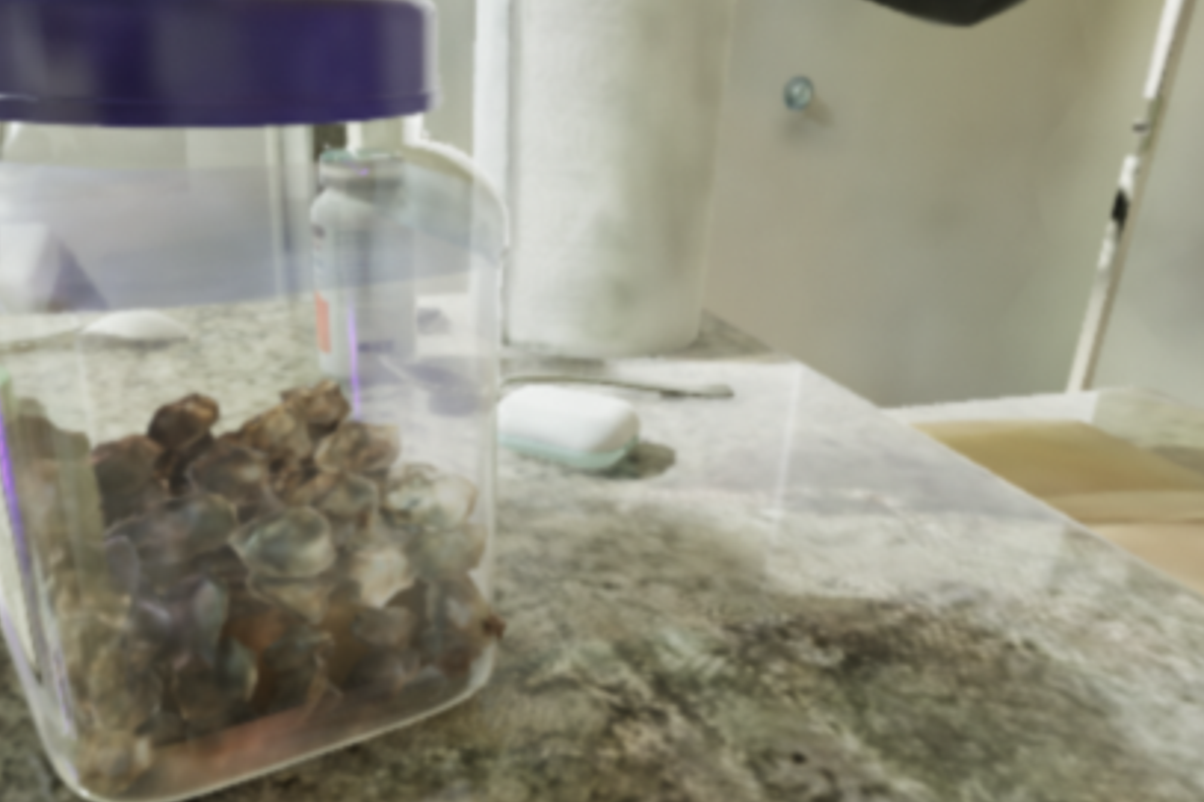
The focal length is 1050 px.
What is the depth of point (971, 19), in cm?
6.8
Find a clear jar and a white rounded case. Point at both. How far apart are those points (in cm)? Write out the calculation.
Clear jar: pixel (297, 531), depth ≈ 22.9 cm
White rounded case: pixel (572, 439), depth ≈ 42.1 cm
Difference in the image plane ≈ 7.8 cm
Depth difference = 42.1 − 22.9 = 19.2 cm
Total distance = √(difference in the image plane² + depth difference²) = √(7.8² + 19.2²) = 20.7 cm
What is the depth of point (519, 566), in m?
0.356
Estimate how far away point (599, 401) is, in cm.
44.2
